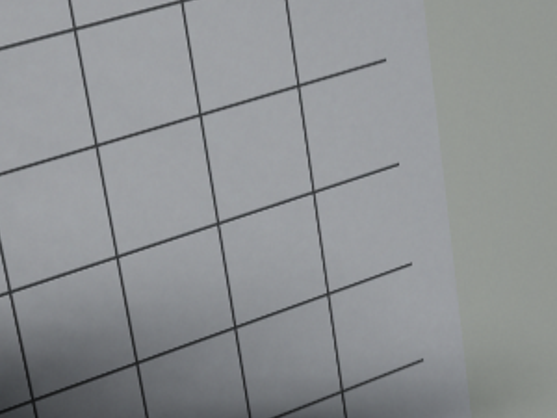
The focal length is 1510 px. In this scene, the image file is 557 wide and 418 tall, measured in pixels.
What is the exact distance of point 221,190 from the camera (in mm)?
230

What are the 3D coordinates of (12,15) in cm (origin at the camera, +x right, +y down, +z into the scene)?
(-3.7, -2.7, 20.7)

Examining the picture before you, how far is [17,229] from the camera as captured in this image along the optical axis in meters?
0.213

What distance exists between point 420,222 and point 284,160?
0.029 meters

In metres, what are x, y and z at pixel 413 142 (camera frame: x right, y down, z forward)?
(0.021, -0.011, 0.248)

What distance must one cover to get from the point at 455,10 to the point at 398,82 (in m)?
0.015

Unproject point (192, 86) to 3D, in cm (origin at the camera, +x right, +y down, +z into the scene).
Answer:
(-1.3, -1.8, 22.4)

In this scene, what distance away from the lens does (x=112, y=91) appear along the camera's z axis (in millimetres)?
217

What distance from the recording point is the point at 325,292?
24.4 cm

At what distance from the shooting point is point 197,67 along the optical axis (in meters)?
0.224

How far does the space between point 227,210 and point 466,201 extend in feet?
0.151

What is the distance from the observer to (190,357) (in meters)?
0.233

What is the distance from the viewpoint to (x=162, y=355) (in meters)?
0.230

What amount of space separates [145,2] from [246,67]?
0.020 metres

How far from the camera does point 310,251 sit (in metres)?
0.241

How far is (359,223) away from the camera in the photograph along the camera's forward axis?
0.245 metres

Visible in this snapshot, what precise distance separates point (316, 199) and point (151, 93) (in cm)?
3.5
